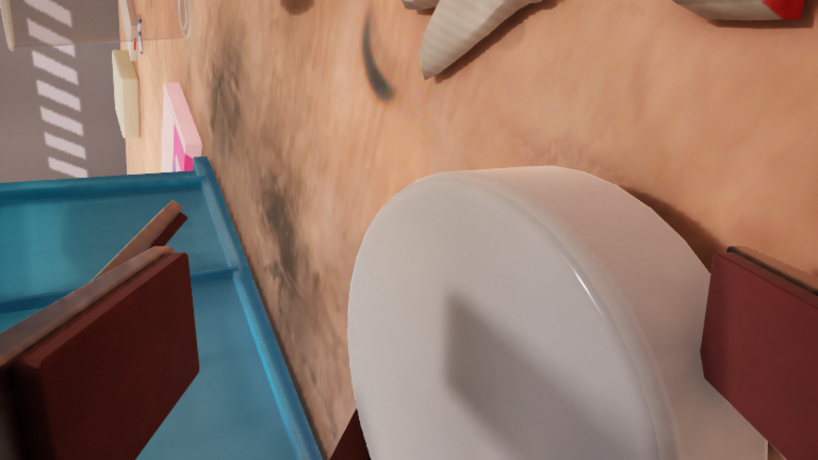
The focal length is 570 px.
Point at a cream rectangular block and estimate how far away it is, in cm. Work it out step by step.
Pixel: (125, 75)
Edge pixels: (124, 50), (129, 138)
Span in pixels = sqrt((129 - 124)^2 + (138 - 50)^2) = 88 px
Real span: about 15.1 cm
Depth = focal length * real span / span in pixels = 570 * 15.1 / 88 = 97.8 cm
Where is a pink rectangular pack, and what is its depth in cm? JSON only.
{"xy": [180, 118], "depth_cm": 61.0}
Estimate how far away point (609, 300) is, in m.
0.10
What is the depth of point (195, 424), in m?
0.38
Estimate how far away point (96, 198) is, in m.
0.50
